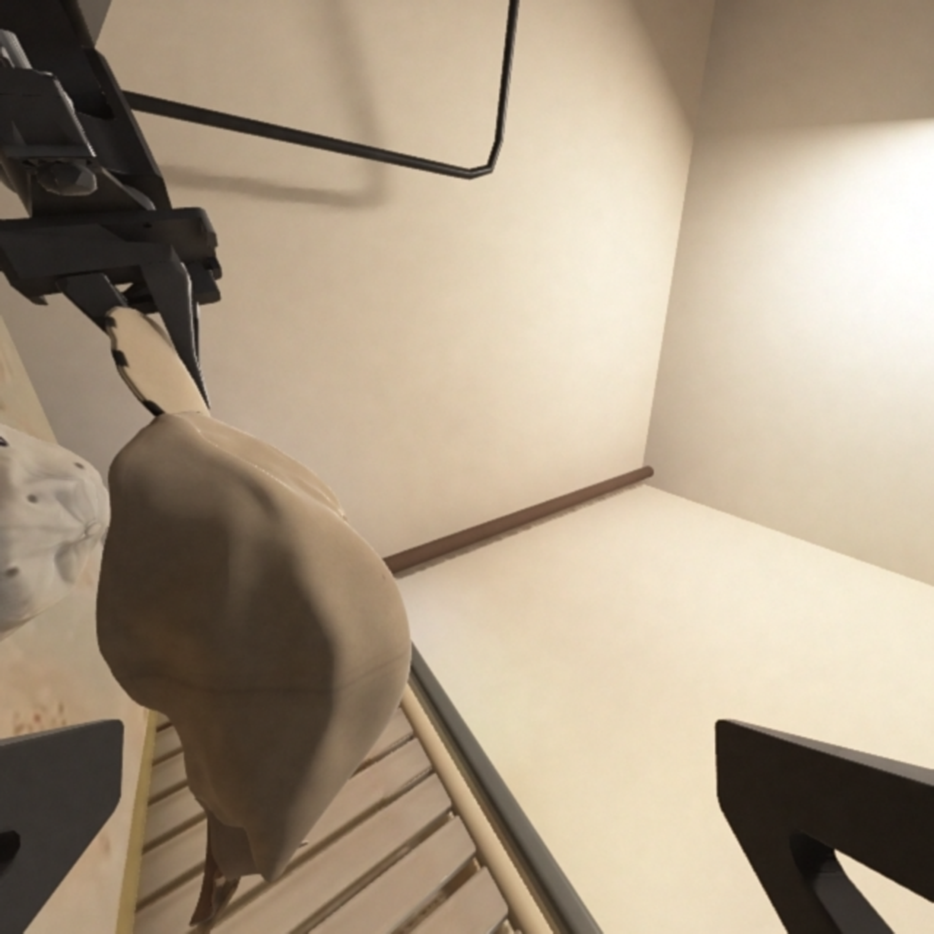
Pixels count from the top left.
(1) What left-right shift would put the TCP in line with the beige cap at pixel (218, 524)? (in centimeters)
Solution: left: 7.4
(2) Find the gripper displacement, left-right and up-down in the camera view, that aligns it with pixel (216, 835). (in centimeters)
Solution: left: 9.0 / down: 9.1
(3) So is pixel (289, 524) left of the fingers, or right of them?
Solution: left
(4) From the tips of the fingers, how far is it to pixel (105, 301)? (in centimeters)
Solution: 25.9
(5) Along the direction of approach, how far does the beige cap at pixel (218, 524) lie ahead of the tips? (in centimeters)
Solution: 6.0
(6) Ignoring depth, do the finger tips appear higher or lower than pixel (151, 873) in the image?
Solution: higher
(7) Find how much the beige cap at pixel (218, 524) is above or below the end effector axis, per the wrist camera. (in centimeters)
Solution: up: 3.3
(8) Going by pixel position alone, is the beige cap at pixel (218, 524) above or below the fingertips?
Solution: above
